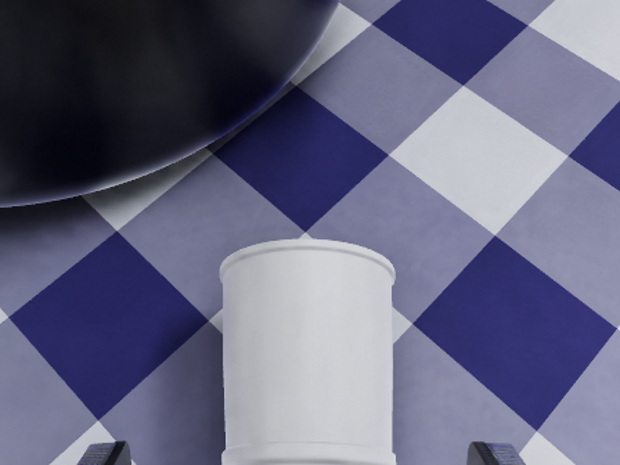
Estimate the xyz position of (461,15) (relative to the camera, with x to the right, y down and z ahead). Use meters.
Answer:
(0.057, -0.082, 0.245)

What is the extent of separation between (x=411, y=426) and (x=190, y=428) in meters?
0.060

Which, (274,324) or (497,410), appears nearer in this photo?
(274,324)

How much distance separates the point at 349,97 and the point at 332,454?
0.435 feet

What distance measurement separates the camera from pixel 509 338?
185 millimetres

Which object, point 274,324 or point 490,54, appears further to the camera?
point 490,54

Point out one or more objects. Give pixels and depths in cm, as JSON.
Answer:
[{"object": "white container", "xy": [303, 447], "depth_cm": 13.2}]

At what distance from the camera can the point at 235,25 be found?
6.50 inches

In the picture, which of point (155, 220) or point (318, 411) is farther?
point (155, 220)

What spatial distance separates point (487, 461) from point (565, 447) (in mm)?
80

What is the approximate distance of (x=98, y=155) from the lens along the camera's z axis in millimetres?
174

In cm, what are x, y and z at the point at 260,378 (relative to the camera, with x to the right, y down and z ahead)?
(-1.1, 3.2, 14.1)

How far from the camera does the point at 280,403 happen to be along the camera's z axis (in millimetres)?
137

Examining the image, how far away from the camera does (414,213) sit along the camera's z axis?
20.4cm

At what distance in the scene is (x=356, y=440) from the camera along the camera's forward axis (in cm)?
13.7

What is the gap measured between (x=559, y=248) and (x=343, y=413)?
99mm

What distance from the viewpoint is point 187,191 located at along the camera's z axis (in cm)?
20.8

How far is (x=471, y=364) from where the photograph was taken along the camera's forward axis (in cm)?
18.2
